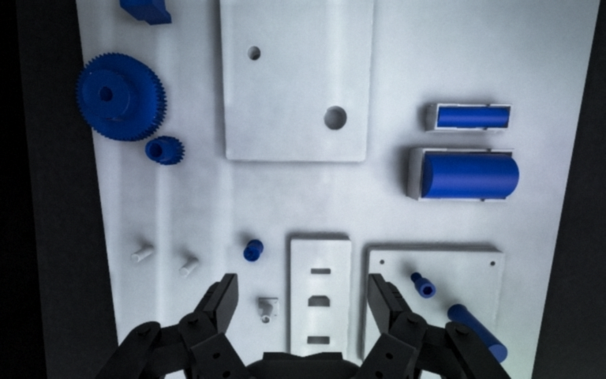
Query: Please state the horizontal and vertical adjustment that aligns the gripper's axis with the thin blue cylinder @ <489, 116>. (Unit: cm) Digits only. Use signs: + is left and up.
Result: (-13.4, +11.1)
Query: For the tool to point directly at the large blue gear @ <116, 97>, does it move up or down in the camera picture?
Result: up
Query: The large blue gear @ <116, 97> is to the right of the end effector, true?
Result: no
